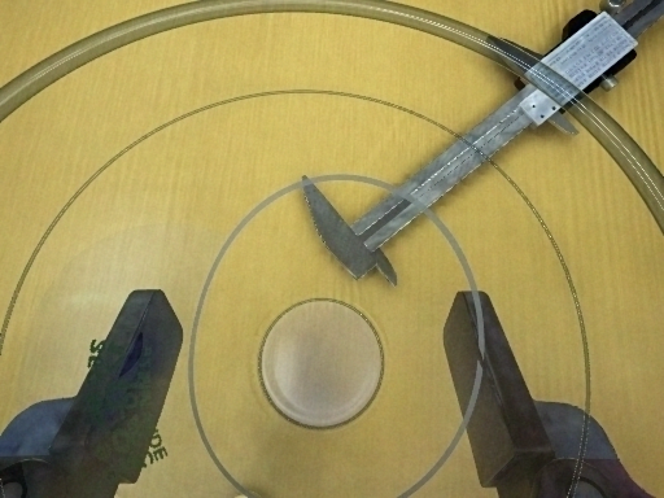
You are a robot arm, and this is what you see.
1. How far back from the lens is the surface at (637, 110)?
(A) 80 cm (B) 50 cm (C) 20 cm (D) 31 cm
C
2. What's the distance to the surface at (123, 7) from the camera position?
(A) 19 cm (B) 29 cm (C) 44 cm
A
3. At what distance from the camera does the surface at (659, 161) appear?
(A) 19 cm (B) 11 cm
A
